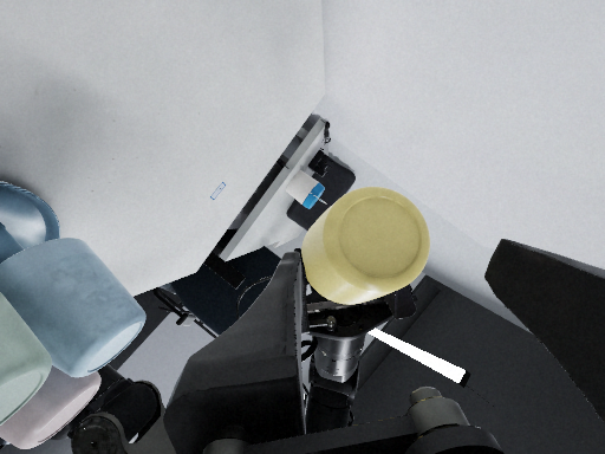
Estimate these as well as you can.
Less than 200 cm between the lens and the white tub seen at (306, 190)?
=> yep
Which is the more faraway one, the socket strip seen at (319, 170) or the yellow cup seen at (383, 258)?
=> the socket strip
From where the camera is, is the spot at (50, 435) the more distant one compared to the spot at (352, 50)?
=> nope
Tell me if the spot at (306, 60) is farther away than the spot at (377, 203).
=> yep
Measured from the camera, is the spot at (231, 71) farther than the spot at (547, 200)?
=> nope
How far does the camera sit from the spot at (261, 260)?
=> 137.3 cm
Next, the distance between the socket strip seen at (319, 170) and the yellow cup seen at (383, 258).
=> 96.4 cm
